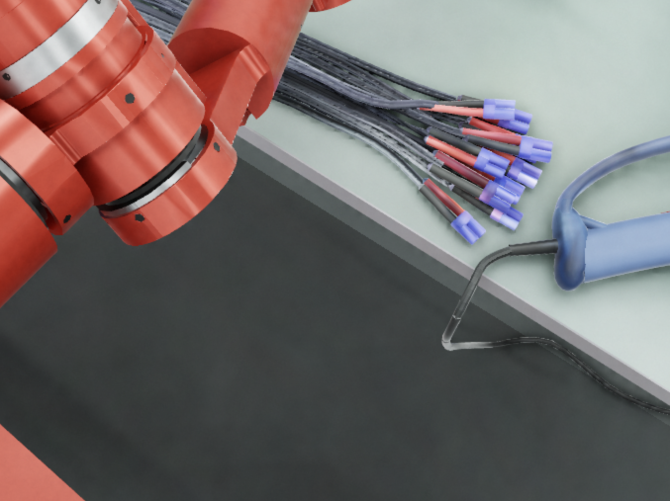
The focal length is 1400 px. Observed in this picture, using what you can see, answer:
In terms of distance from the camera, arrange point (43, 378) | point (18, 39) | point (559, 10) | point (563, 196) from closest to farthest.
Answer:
1. point (18, 39)
2. point (563, 196)
3. point (559, 10)
4. point (43, 378)

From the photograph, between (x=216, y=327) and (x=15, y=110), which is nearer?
(x=15, y=110)

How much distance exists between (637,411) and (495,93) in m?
0.838

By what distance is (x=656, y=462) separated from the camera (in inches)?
71.92

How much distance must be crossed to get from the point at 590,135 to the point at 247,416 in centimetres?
79.1

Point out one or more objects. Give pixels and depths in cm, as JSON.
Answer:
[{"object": "connector cable", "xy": [508, 112], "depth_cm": 109.7}, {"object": "blue heat gun", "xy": [622, 252], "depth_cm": 105.9}, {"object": "grey cable", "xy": [311, 73], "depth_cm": 110.3}, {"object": "heat gun cord", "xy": [477, 278], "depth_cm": 106.0}]

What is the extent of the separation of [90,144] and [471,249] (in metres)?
0.482

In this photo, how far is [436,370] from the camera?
183.1 cm

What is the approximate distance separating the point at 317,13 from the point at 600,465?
2.972 feet

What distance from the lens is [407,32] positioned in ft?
3.726

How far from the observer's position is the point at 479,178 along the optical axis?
1085 millimetres

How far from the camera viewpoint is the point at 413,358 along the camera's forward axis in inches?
72.13

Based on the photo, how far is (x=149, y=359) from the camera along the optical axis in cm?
179.3

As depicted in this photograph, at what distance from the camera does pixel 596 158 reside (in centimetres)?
112.1

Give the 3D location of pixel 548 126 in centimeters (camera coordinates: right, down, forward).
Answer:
(17.1, -9.9, 112.5)

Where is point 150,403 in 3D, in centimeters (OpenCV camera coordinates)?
(-23.3, 19.4, 177.6)

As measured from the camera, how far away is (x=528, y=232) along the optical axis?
3.594ft
